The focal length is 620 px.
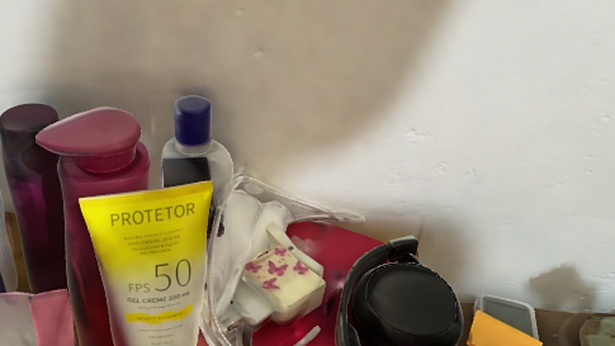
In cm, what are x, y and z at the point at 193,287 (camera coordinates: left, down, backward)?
(7.0, 6.9, -37.1)

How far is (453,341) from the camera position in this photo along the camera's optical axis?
0.387 m

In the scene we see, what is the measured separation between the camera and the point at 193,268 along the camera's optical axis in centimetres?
36.5

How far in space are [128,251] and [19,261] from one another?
233mm

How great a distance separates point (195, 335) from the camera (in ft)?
1.310

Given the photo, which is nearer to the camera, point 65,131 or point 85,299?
point 65,131

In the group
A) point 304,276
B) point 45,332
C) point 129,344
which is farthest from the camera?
point 304,276

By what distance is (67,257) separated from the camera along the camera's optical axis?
0.393 m

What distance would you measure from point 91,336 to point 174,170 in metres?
0.132

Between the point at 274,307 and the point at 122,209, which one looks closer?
the point at 122,209

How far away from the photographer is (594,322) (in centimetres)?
52.5

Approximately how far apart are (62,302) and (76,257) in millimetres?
73

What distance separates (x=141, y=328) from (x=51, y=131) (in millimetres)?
132

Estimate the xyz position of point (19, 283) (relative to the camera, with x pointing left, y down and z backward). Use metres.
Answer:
(0.242, 0.093, -0.499)

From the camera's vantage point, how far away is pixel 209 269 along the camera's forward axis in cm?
37.5

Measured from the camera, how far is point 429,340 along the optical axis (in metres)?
0.378

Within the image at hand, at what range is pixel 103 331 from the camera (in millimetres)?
414
